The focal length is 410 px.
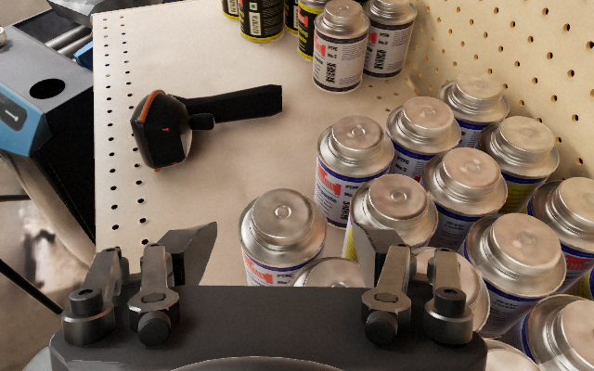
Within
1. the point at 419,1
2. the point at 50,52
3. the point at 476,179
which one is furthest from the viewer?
the point at 50,52

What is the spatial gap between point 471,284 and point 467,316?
0.616 feet

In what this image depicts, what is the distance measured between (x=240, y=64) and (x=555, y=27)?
37.4 cm

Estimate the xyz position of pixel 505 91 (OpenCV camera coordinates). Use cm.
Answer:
(20.5, -9.3, 40.1)

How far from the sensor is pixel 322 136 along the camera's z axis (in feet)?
1.195

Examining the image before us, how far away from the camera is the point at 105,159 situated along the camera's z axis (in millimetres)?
452

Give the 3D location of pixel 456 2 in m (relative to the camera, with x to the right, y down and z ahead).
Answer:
(0.172, -0.198, 0.441)

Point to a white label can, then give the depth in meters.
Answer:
[335,37], 0.467 meters

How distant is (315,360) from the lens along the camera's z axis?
0.080m

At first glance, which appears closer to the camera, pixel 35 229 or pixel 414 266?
pixel 414 266

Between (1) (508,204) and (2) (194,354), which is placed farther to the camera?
(1) (508,204)

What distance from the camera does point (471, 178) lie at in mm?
308

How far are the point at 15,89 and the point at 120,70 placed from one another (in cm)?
71.3

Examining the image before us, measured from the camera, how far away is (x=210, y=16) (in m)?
0.651

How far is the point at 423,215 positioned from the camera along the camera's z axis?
0.291 meters

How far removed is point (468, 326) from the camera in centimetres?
8.3

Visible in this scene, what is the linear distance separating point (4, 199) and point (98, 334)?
5.817 feet

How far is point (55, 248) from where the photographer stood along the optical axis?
5.473 feet
